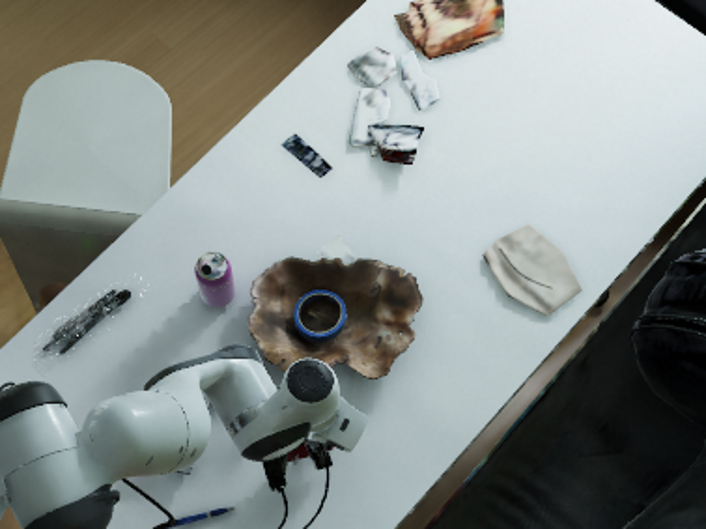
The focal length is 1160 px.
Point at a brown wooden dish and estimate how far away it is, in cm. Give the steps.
Location: (374, 298)
Edge pixels: (254, 308), (410, 322)
Span in the image = √((410 - 254)² + (322 - 308)²) = 157 px
Real span ≈ 28.3 cm
Depth = focal length · real span / span in the image = 1160 · 28.3 / 157 = 209.1 cm
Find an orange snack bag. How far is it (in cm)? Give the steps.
Location: (445, 25)
Edge pixels: (405, 35), (504, 6)
Span in the image = √((504 - 405)² + (35 - 6)²) = 103 px
Real span ≈ 21.5 cm
Depth = focal length · real span / span in the image = 1160 · 21.5 / 103 = 242.1 cm
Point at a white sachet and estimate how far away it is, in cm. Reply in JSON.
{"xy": [426, 90], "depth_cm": 232.2}
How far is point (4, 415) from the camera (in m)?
1.395
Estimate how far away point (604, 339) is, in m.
2.362
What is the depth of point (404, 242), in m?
2.206
